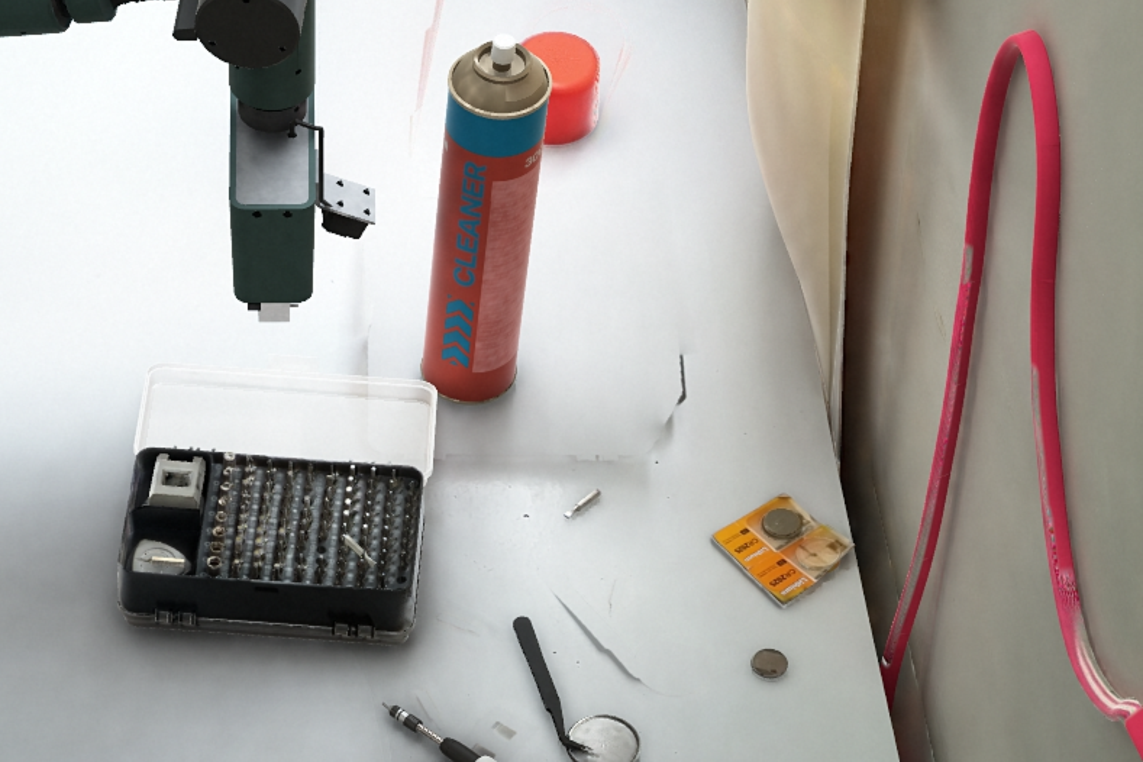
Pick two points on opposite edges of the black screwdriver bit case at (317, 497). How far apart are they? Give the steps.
Real size ~ 16.3 cm
Endpoints: (130, 484), (424, 506)
Size in pixels = sqrt((424 - 130)**2 + (506 - 484)**2) = 295 px
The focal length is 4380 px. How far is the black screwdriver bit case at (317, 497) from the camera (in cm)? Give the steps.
Distance from the camera = focal length * real size / size in pixels = 4380 * 16.3 / 295 = 242.0 cm
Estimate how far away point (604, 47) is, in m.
2.72
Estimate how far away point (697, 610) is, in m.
2.40
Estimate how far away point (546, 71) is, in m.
2.35
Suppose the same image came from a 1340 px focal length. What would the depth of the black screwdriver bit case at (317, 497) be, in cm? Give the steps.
Distance from the camera = focal length * real size / size in pixels = 1340 * 16.3 / 295 = 74.0 cm
